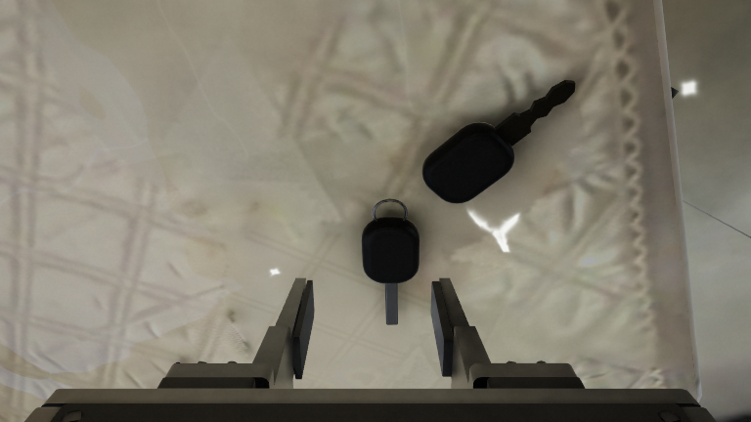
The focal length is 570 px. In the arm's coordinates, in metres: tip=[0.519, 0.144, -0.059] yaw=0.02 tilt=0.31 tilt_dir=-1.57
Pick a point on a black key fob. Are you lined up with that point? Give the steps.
Black key fob: at (396, 236)
Where the gripper would land: (373, 243)
Offset right in the image ≈ 0.010 m
Offset up in the image ≈ 0.004 m
Image right, in the arm's axes = (cos(yaw), sin(yaw)) = (cos(0.02), sin(0.02)) = (1.000, 0.020)
Image up, in the arm's axes = (-sin(yaw), cos(yaw)) = (-0.020, 1.000)
Move = offset right * image right + offset up * image up = 0.010 * (1.000, 0.020) + 0.004 * (-0.020, 1.000) = (0.010, 0.004) m
Target = tip + move = (0.519, 0.144) + (0.010, 0.004) = (0.529, 0.148) m
Distance to move = sqrt(0.010^2 + 0.004^2) = 0.011 m
Lined up (within 0.02 m)? 0.011 < 0.02, so yes
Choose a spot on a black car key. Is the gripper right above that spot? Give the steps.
Black car key: at (468, 176)
Where the gripper would land: (373, 243)
Offset right in the image ≈ 0.038 m
Offset up in the image ≈ 0.035 m
Image right, in the arm's axes = (cos(yaw), sin(yaw)) = (cos(0.02), sin(0.02)) = (1.000, 0.020)
Image up, in the arm's axes = (-sin(yaw), cos(yaw)) = (-0.020, 1.000)
Move = offset right * image right + offset up * image up = 0.038 * (1.000, 0.020) + 0.035 * (-0.020, 1.000) = (0.037, 0.036) m
Target = tip + move = (0.519, 0.144) + (0.037, 0.036) = (0.556, 0.180) m
Distance to move = sqrt(0.037^2 + 0.036^2) = 0.052 m
Lined up (within 0.02 m)? 0.052 >= 0.02, so no
